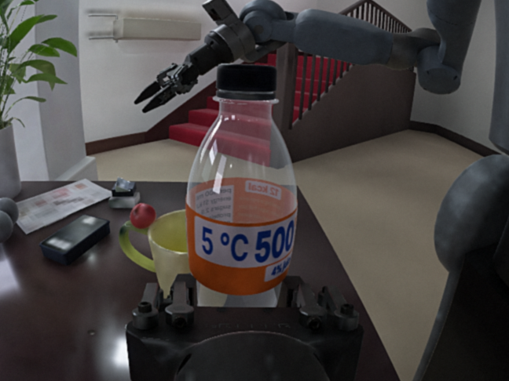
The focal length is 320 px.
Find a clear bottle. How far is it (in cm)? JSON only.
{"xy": [255, 194], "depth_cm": 15.1}
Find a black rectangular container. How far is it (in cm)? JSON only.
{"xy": [97, 230], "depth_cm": 46.4}
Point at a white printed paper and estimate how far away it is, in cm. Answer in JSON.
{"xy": [86, 196], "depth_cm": 61.8}
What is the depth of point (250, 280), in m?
0.170
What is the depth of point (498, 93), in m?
0.159
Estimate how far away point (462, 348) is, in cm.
23.5
